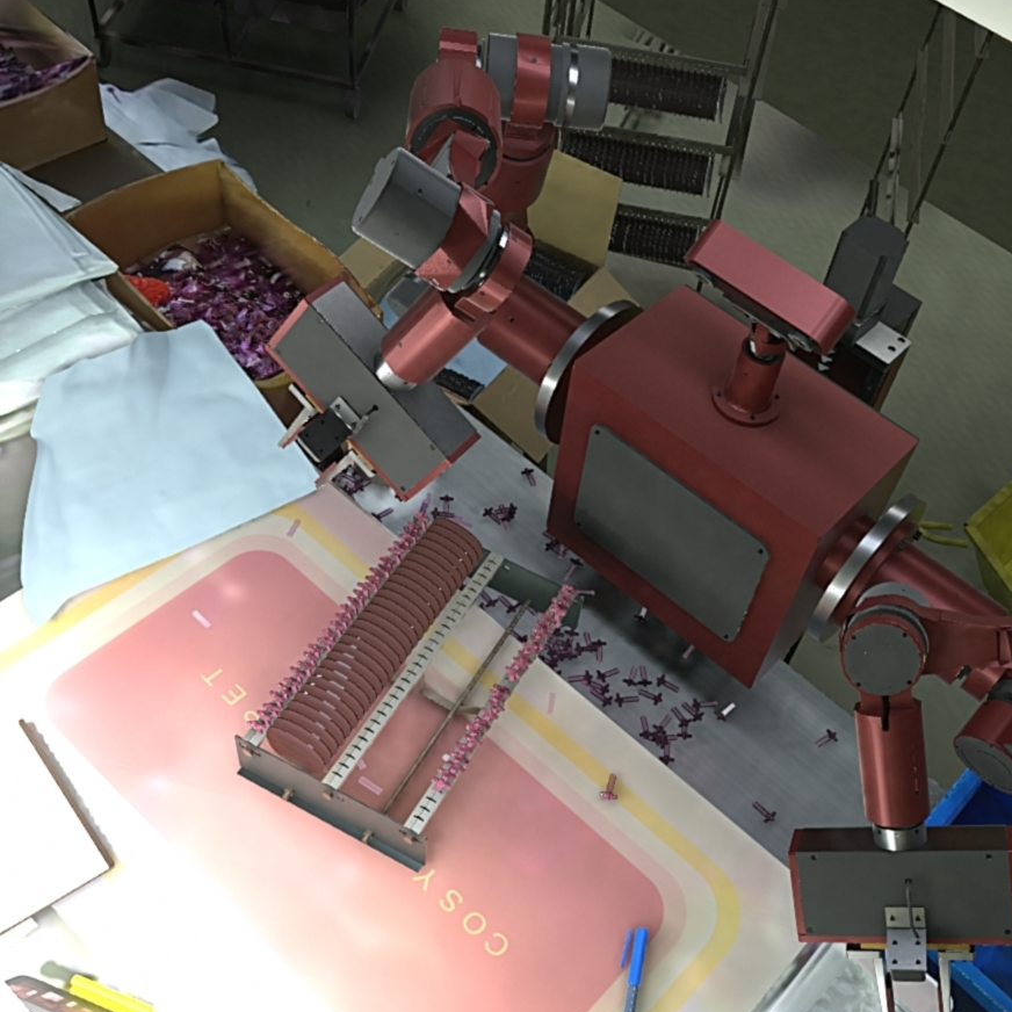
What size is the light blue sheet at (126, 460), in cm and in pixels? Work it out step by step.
Physical size ≈ 28.4 cm
Edge pixels: (26, 509), (261, 394)
Size in pixels = √((261 - 26)² + (509 - 394)²) = 262 px
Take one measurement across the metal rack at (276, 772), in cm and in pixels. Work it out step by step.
Physical size ≈ 32.4 cm
Edge pixels: (318, 818), (489, 551)
Size in pixels = √((489 - 318)² + (818 - 551)²) = 317 px
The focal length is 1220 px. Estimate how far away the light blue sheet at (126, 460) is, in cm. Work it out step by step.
Distance = focal length · physical size / size in pixels = 1220 · 28.4 / 262 = 132.2 cm
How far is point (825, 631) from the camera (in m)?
1.223
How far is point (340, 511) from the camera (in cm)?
133.1
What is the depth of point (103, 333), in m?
1.380
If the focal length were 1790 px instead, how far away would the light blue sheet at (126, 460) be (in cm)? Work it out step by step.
Distance = focal length · physical size / size in pixels = 1790 · 28.4 / 262 = 194.0 cm
